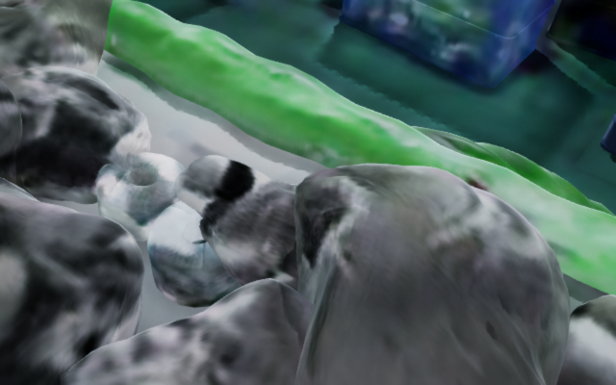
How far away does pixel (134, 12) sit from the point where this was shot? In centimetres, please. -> Maybe 35.8 cm.
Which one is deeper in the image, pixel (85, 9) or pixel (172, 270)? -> Pixel (85, 9) is the more distant one.
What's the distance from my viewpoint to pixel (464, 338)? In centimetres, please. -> 12.6 cm.
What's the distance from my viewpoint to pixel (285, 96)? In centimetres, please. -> It's about 31.1 cm away.
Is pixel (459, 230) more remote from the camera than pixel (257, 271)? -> No.
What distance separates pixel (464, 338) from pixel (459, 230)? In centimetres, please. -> Best guess: 2.5 cm.
